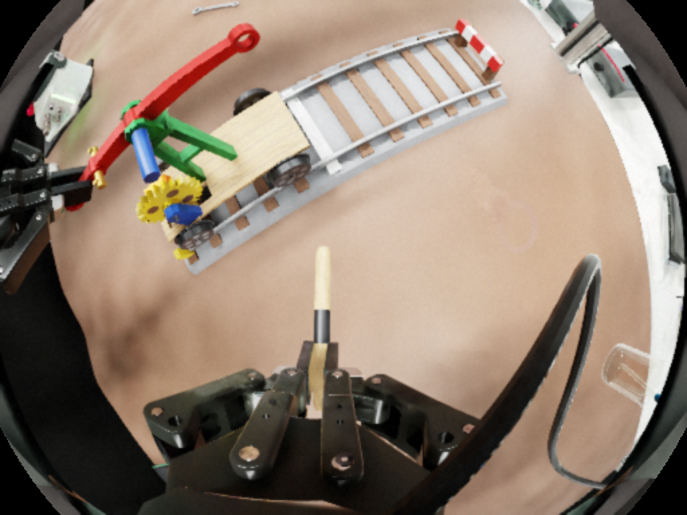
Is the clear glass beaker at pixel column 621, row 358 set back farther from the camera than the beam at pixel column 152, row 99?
Yes
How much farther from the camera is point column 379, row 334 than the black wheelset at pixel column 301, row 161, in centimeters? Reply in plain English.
Taking the black wheelset at pixel column 301, row 161 as the reference, point column 379, row 334 is farther away by 7.1 cm.
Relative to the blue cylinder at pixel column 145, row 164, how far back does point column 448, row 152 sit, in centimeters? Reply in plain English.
The depth of point column 448, row 152 exceeds that of the blue cylinder at pixel column 145, row 164 by 18.1 cm.
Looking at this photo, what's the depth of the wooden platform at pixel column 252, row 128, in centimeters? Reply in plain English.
The estimated depth of the wooden platform at pixel column 252, row 128 from the camera is 25.5 cm.
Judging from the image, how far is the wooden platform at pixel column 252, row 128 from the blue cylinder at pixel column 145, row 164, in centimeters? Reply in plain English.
The estimated distance from the blue cylinder at pixel column 145, row 164 to the wooden platform at pixel column 252, row 128 is 15.7 cm.
